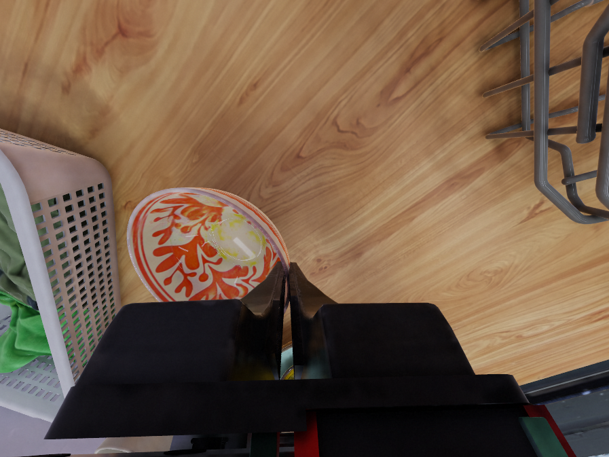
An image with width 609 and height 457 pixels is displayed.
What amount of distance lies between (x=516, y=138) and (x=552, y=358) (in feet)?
0.825

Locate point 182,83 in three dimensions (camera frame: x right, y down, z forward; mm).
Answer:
(-110, -128, 197)

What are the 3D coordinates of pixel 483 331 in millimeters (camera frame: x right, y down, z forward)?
(198, 116, 247)

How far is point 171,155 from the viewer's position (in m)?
0.219

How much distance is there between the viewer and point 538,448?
0.079 ft

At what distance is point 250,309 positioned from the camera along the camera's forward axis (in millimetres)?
67

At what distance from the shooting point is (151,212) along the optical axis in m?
0.137

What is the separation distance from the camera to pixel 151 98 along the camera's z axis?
0.204 m

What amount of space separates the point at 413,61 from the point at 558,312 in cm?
28.1

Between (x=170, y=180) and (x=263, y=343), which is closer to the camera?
(x=263, y=343)

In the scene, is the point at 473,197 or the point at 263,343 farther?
the point at 473,197

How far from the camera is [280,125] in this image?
0.654 feet

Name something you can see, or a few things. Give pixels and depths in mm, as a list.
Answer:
- white basket [28, 157]: 157 mm

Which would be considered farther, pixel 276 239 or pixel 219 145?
pixel 219 145

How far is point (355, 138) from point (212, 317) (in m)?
0.196

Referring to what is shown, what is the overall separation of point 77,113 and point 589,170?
1.514 ft

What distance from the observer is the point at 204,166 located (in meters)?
0.219

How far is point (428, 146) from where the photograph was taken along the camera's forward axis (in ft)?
0.632
